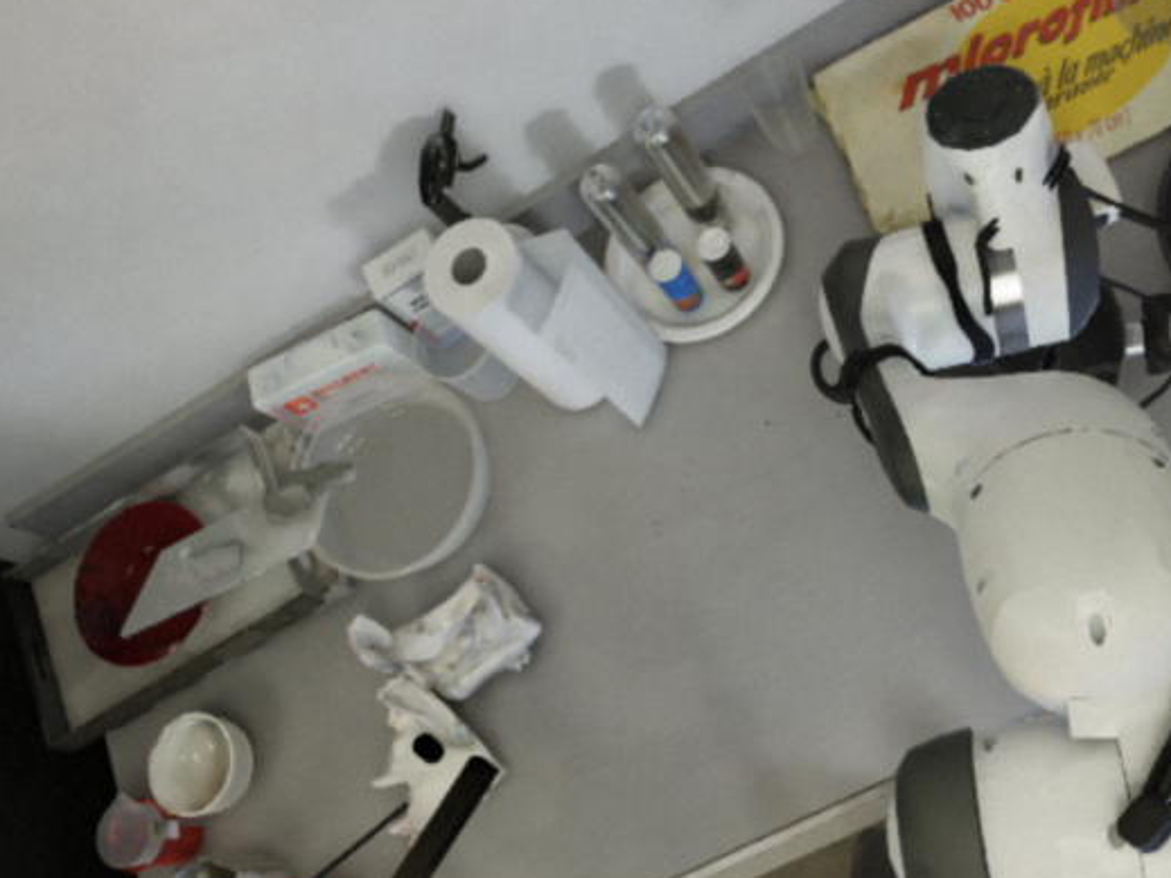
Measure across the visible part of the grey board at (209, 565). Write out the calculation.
True span ≈ 34.8 cm
Edges: (128, 616), (356, 475)
Span in the image = √((356 - 128)² + (616 - 475)²) = 268 px
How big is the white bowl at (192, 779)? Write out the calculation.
True span ≈ 13.5 cm
Edges: (148, 765), (252, 765)
Span in the image = 252 - 148 = 104 px
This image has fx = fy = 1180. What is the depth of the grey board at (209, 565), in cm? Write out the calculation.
Depth = focal length · true span / span in the image = 1180 · 34.8 / 268 = 153.2 cm
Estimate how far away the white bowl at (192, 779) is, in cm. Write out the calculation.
Depth = focal length · true span / span in the image = 1180 · 13.5 / 104 = 153.2 cm
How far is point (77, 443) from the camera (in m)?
1.534
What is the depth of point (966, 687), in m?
1.241
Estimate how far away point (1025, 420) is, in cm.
57.5
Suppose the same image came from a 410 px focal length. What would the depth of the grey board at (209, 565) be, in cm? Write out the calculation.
Depth = focal length · true span / span in the image = 410 · 34.8 / 268 = 53.2 cm
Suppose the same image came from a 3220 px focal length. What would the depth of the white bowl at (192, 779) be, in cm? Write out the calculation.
Depth = focal length · true span / span in the image = 3220 · 13.5 / 104 = 418.0 cm
